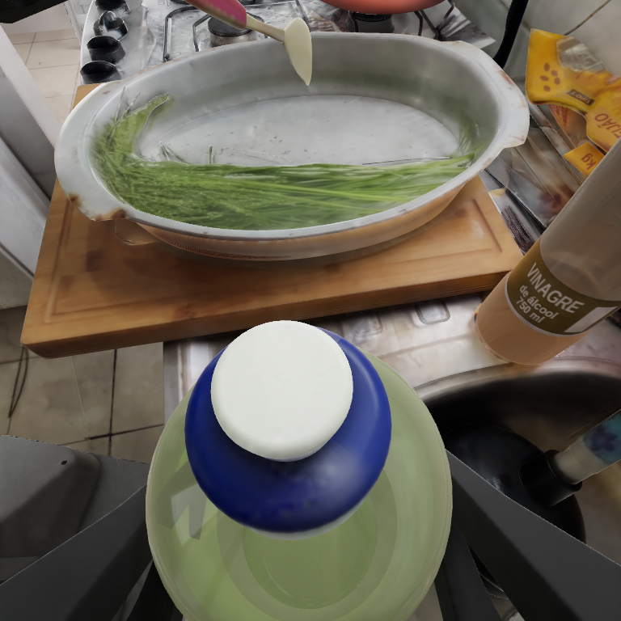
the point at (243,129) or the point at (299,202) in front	the point at (299,202)
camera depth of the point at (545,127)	45.8 centimeters
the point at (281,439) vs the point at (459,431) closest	the point at (281,439)
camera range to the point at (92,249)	32.9 centimeters
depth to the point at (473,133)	35.3 centimeters
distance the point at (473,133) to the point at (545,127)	17.5 centimeters
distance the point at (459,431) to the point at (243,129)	34.8 centimeters
